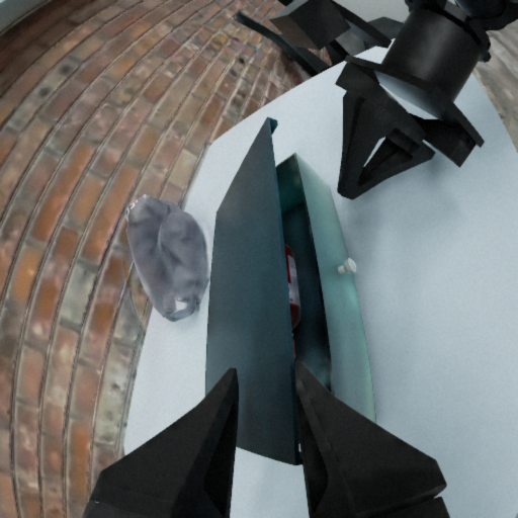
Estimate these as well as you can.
(1) Pixel (411,125) and the grey baseball cap at (180,243), which one is more close to the robot fingers? Format: JSON
Solution: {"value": "pixel (411,125)"}
(2) Is pixel (226,211) on the gripper's right or left side? Format: JSON
Solution: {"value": "left"}
(3) Where is pixel (256,247) relative to my fingertips, in my own frame? Answer in cm. Format: JSON Use signs: + is right and up and forward.
Solution: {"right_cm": -0.5, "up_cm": 3.7, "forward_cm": 7.1}
(4) How far does the arm still need to advance before the fingertips are even with pixel (226,211)? Answer in cm. Format: JSON
Solution: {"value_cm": 17.9}
